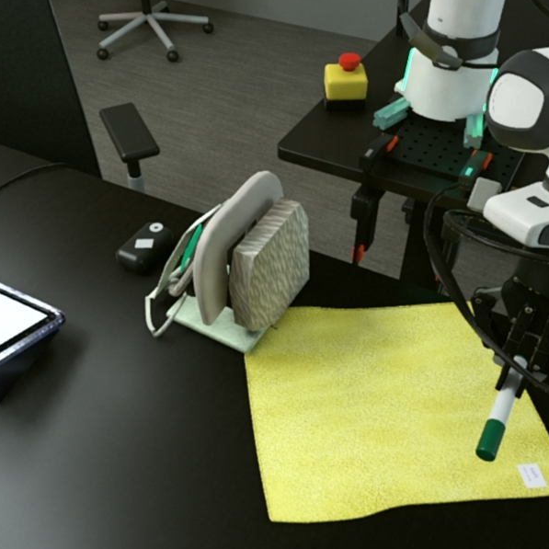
Input: What's the emergency stop button at 338,87's width? Give it in m.
Output: The emergency stop button at 338,87: about 0.077 meters.
